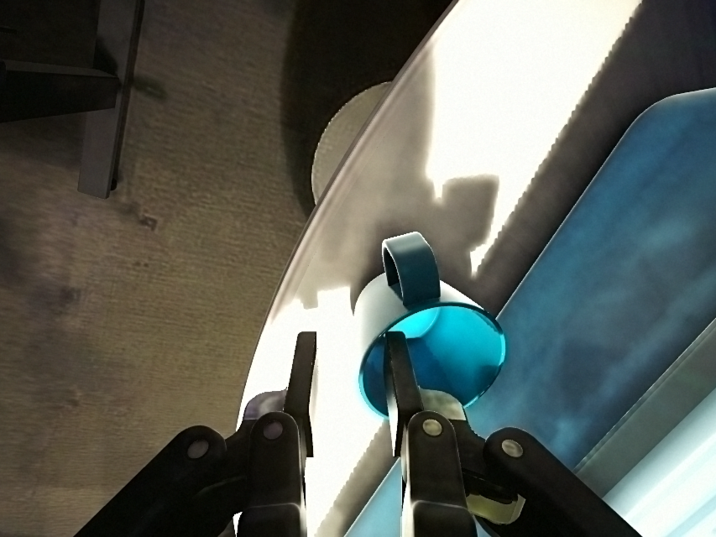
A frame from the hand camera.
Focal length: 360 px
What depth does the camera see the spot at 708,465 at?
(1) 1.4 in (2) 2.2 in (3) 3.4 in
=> (3)
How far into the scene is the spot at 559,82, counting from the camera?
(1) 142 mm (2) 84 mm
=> (1)
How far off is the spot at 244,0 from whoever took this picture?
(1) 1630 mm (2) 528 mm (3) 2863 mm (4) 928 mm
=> (4)
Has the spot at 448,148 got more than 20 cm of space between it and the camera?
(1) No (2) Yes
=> (1)
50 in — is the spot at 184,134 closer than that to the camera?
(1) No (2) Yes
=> (2)
